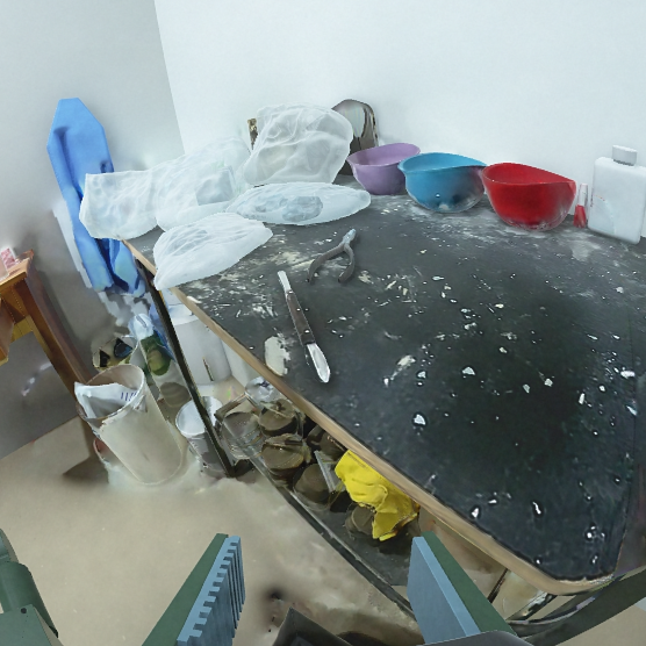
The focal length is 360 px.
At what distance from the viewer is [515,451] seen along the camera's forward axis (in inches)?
6.67

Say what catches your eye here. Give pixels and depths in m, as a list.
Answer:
- white container (610, 214): 0.352 m
- translucent plastic bag (207, 238): 0.425 m
- red bowl (524, 205): 0.368 m
- tall white bucket (134, 440): 1.057 m
- blue bowl (450, 194): 0.438 m

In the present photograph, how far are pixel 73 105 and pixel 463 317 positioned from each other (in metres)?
1.568

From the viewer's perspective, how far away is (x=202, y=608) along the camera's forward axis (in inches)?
2.22

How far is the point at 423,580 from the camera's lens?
7.7cm

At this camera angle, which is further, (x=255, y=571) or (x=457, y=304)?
(x=255, y=571)

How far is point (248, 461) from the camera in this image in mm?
1263

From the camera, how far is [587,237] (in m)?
0.375

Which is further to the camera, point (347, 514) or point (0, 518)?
point (0, 518)

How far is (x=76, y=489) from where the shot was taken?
3.815 feet

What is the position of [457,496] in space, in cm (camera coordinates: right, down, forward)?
(6.6, 8.5, 15.6)

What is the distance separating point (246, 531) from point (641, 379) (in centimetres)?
114.9

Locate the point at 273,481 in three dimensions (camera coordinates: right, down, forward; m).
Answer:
(-0.119, 0.389, 0.828)

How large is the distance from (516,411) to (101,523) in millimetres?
1445

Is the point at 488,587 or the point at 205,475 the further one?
the point at 205,475

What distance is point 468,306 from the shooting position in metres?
0.288

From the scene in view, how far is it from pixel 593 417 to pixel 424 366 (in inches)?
4.65

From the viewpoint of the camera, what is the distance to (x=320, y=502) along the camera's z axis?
720mm
